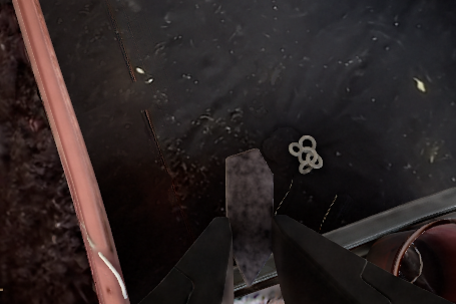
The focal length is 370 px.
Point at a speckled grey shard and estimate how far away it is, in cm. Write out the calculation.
Position in the image: (248, 177)
Edges: (249, 149), (249, 285)
Apparent span = 285 - 149 = 136 px
Actual span ≈ 3.9 cm
Depth = focal length * actual span / apparent span = 370 * 3.9 / 136 = 10.6 cm
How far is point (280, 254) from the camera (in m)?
0.094
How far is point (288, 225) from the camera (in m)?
0.095
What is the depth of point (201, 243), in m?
0.085
